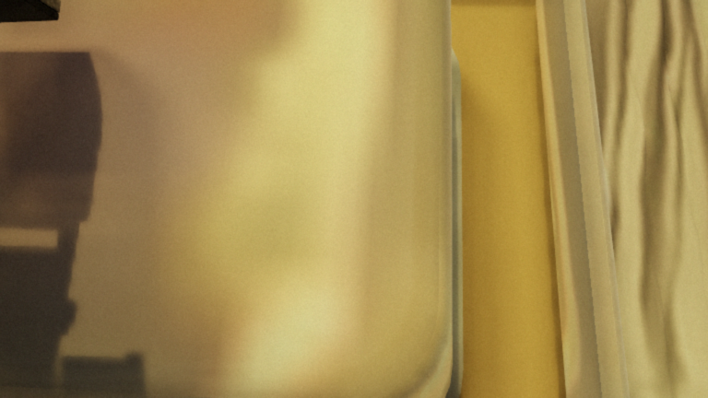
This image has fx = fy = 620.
Query: Which is closer to where the photo was taken from, pixel (296, 205) or pixel (684, 342)?
Result: pixel (296, 205)
Query: Distance between pixel (684, 342) and pixel (374, 356) please
(in metres) Digits only.
Result: 0.097
Query: Along the viewing direction, how far away is pixel (548, 47)? (in metres) Digits only.
Result: 0.202
Query: What's the distance to pixel (374, 356) from the camera position? (in metres) Digits only.
Result: 0.122
Query: Which is further into the scene, pixel (661, 372) or pixel (109, 383)?
Result: pixel (661, 372)
Query: How far into the scene is pixel (304, 23), counting from the camera? (in metres) Digits only.
Result: 0.152
Query: Length of the straight line joining pixel (304, 23) and pixel (109, 383)? (in metres) Digits only.
Result: 0.093
